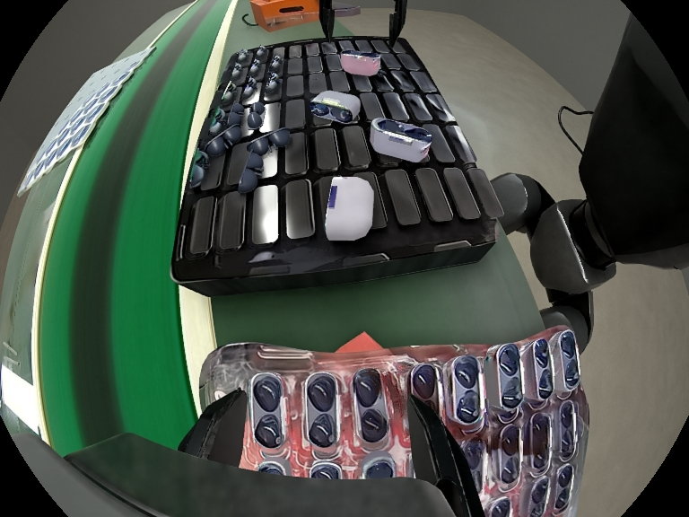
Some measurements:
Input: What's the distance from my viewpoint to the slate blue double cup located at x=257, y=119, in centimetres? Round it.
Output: 26 cm, roughly.
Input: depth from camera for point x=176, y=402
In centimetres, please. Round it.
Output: Roughly 21 cm.
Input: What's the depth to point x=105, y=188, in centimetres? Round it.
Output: Its depth is about 34 cm.
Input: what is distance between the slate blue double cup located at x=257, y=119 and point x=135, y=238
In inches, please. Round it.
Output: Best guess: 10 in.
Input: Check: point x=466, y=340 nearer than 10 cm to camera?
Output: no
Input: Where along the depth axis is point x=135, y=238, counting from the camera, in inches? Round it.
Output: Point x=135, y=238 sits about 12 in away.
